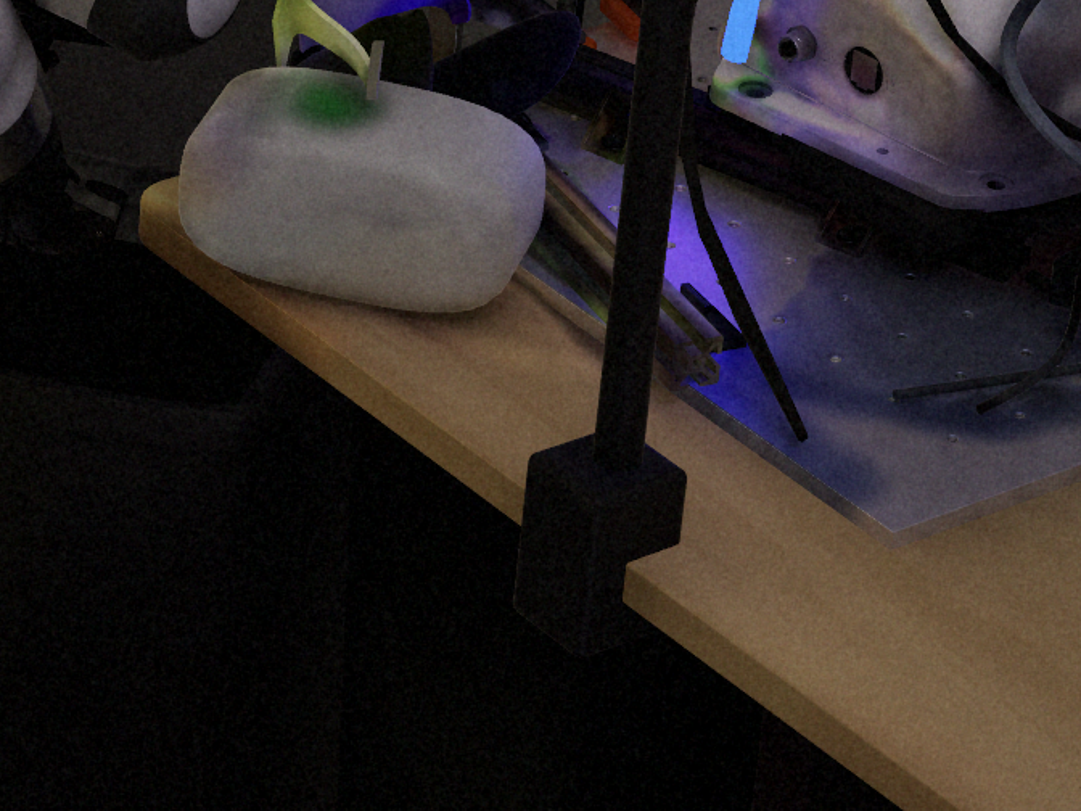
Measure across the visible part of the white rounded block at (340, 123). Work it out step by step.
True span ~ 15.5 cm
Edge pixels: (217, 99), (545, 164)
Span in pixels = sqrt((545 - 217)**2 + (164 - 99)**2) = 334 px
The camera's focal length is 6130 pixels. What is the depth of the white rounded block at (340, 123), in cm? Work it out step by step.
Depth = focal length * true span / span in pixels = 6130 * 15.5 / 334 = 284.5 cm
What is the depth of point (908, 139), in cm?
289.8
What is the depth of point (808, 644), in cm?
260.7
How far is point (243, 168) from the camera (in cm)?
280.9
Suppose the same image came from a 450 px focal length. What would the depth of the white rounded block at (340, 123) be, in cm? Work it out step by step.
Depth = focal length * true span / span in pixels = 450 * 15.5 / 334 = 20.9 cm
